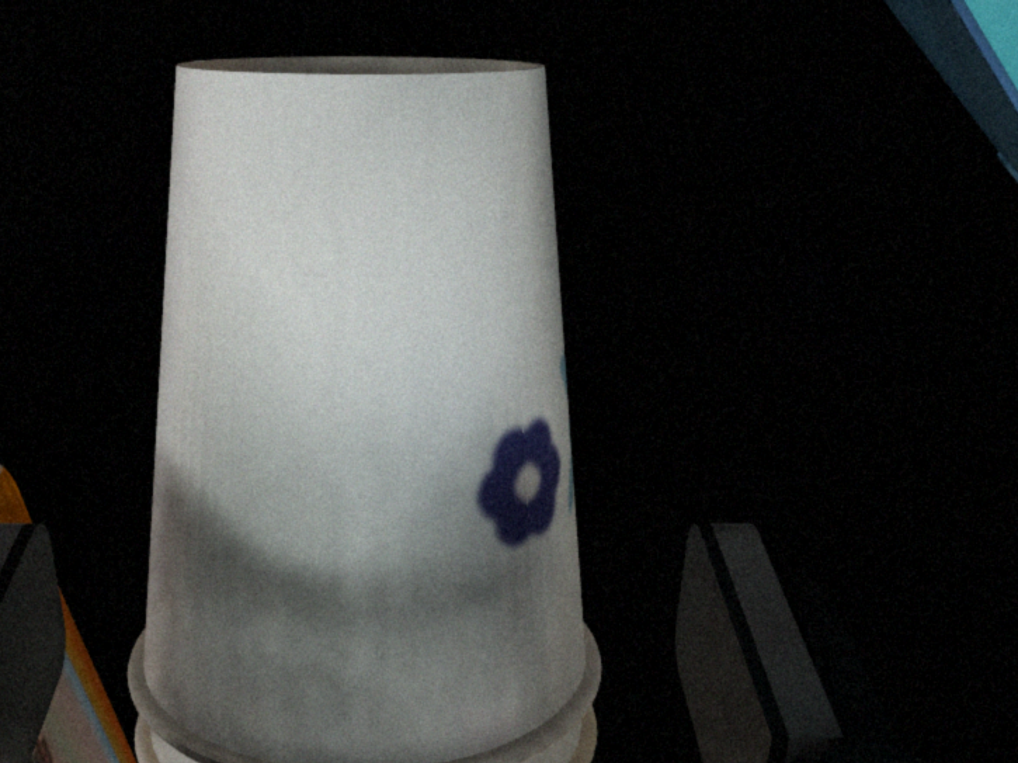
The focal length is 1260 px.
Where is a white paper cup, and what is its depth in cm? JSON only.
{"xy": [325, 187], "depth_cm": 15.2}
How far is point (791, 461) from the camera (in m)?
0.223
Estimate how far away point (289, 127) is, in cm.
15.1
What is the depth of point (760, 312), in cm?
21.2
